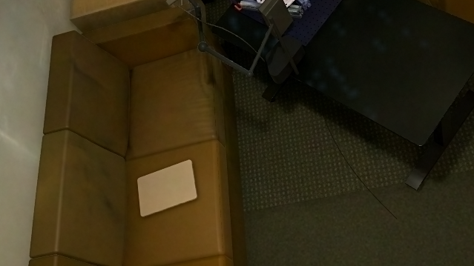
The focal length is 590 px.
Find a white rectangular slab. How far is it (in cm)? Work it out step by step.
Location: (177, 189)
Edges: (138, 198), (194, 178)
Size in pixels = sqrt((194 - 138)^2 + (198 - 178)^2) = 59 px
True size ≈ 30.7 cm
Distance = focal length * true size / size in pixels = 590 * 30.7 / 59 = 307.0 cm
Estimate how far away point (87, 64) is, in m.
3.060
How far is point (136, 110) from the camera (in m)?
3.249
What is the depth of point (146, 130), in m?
3.156
